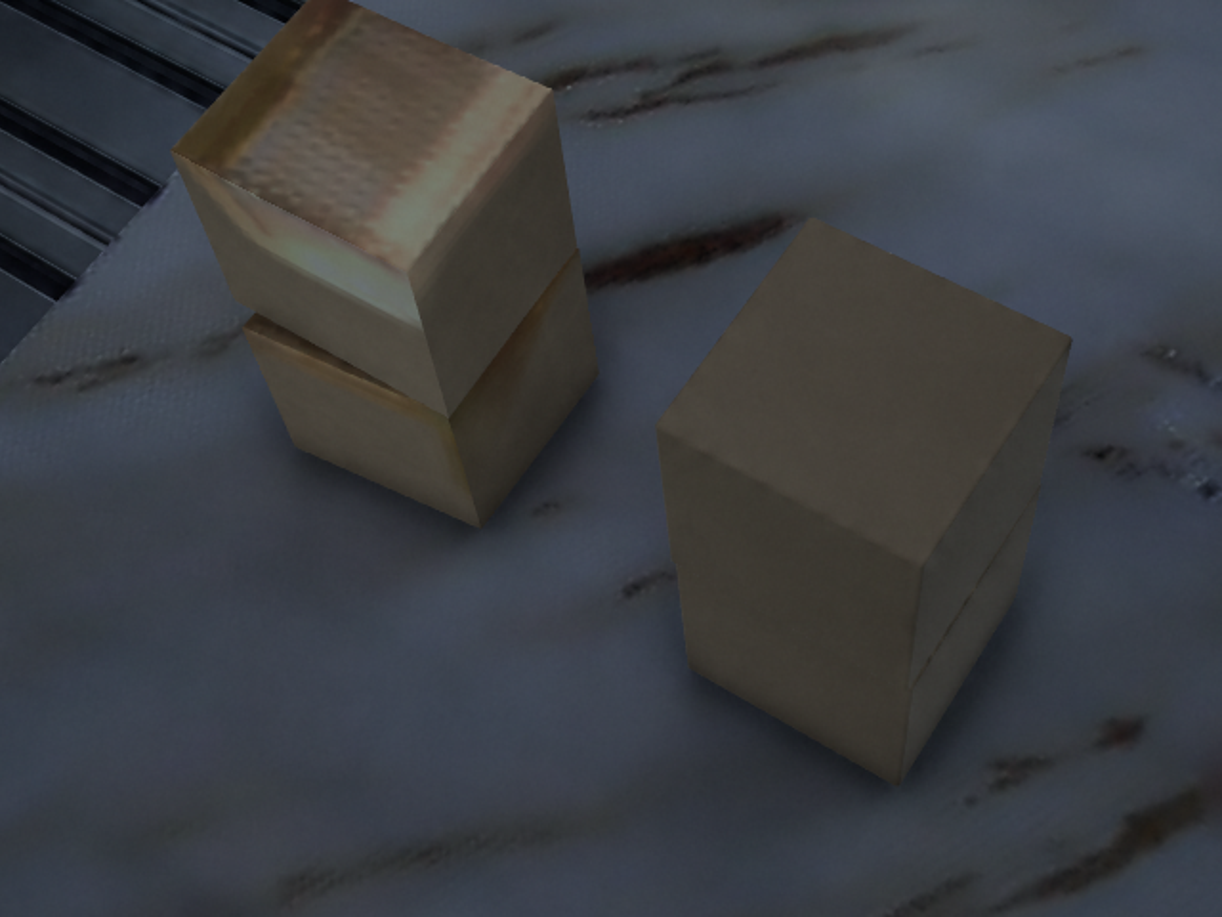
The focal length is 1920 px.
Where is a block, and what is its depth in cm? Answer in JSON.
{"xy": [321, 415], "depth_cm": 50.1}
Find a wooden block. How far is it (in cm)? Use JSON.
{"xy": [346, 182], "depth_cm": 42.0}
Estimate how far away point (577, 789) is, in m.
0.47
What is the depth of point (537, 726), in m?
0.48
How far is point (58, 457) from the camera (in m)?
0.54
